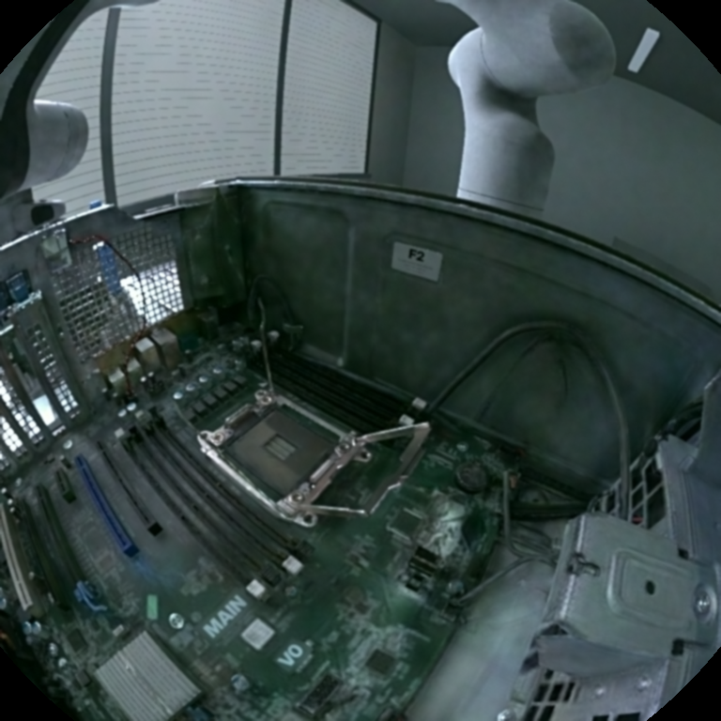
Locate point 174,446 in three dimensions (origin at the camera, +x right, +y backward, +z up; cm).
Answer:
(-12.6, -18.3, -5.8)

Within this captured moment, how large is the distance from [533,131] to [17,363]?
0.605 metres

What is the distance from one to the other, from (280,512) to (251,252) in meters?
0.215

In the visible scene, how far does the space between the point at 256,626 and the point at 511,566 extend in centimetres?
12.1

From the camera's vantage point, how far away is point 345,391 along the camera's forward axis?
23.9cm

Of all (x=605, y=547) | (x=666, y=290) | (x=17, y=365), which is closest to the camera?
(x=605, y=547)

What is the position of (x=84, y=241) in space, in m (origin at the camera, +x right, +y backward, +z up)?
(-0.195, -0.153, 0.084)

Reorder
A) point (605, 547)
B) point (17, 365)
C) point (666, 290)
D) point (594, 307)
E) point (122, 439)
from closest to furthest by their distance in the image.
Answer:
1. point (605, 547)
2. point (666, 290)
3. point (594, 307)
4. point (122, 439)
5. point (17, 365)

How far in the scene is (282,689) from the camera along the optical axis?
0.266ft

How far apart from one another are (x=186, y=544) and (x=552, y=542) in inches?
8.44

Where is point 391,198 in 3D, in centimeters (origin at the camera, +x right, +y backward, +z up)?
(1.8, -16.6, 9.3)

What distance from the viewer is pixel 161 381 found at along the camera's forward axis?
226mm

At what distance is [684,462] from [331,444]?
206 millimetres

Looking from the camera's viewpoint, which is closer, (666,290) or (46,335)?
(666,290)

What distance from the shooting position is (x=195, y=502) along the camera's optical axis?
5.94 inches

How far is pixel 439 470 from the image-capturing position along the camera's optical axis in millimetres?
191

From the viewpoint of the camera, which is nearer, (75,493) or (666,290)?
(666,290)

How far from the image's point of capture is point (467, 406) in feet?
0.700

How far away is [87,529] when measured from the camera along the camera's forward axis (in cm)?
12.2

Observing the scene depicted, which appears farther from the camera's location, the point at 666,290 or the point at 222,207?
the point at 222,207

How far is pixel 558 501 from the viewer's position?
17.4 cm

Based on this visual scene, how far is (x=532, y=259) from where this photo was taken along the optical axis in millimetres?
143

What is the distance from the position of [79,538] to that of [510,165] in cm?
47.1
